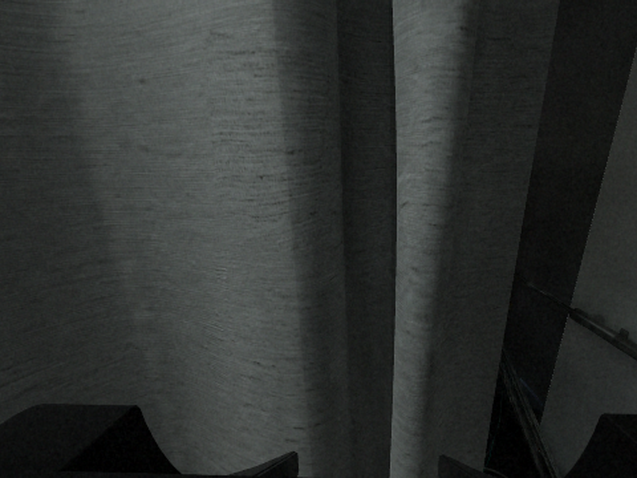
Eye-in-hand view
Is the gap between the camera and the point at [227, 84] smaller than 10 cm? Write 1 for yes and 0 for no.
0
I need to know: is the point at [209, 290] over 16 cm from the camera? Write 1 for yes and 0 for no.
1
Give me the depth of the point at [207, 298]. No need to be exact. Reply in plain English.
Around 22 cm.
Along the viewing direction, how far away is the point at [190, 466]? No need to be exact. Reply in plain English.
Its depth is about 31 cm.
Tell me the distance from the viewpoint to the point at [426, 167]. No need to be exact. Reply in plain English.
Depth: 15 cm.
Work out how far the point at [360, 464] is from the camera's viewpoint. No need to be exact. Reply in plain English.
Maybe 33 cm.
